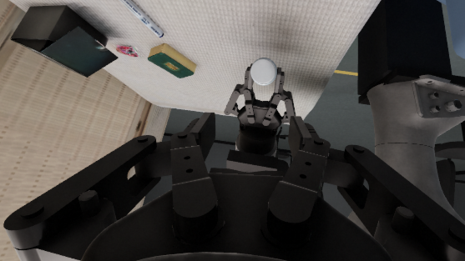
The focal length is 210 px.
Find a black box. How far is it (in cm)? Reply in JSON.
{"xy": [40, 28], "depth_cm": 42.1}
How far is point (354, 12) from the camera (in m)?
0.329
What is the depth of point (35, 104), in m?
0.734
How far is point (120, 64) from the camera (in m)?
0.659
